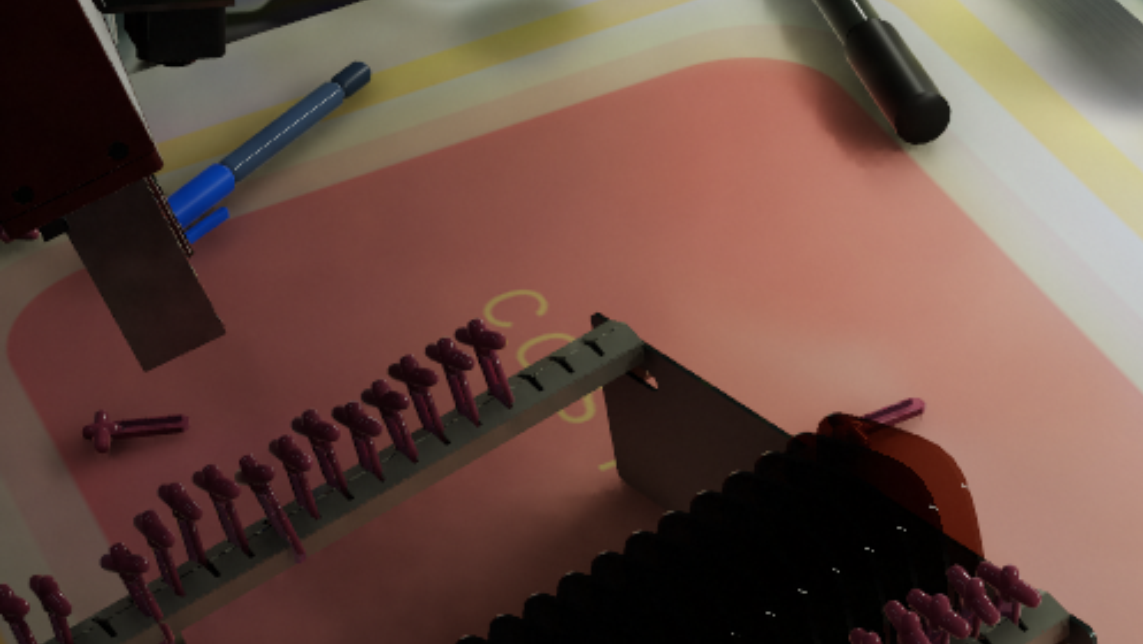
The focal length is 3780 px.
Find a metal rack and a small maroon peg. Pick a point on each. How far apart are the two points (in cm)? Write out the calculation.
Metal rack: at (672, 454), depth ≈ 104.3 cm
Small maroon peg: at (132, 426), depth ≈ 111.2 cm
Offset in the image plane ≈ 16.3 cm
Depth offset = 111.2 - 104.3 = 6.9 cm
Straight-line distance = √(offset in the image plane² + depth offset²) = √(16.3² + 6.9²) = 17.7 cm
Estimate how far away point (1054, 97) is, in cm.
122.1
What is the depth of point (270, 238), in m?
1.195
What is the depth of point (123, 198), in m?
1.001
